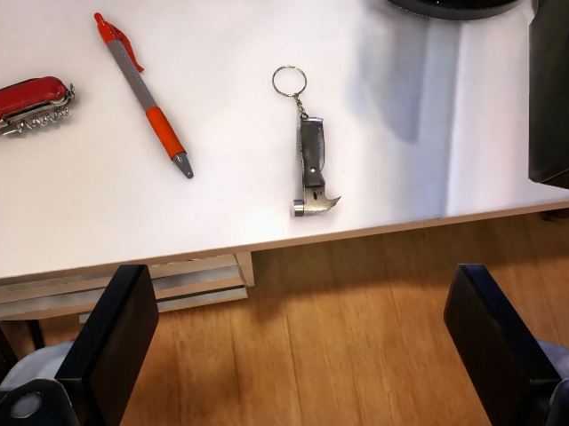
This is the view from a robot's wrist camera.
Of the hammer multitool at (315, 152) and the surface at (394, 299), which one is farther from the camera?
surface at (394, 299)
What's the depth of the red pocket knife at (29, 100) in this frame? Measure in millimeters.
256
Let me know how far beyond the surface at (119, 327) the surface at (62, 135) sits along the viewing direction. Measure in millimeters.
178
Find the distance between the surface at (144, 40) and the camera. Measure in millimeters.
291
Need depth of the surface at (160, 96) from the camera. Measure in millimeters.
281
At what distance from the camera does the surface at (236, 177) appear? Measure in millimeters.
270
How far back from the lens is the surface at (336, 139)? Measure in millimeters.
282
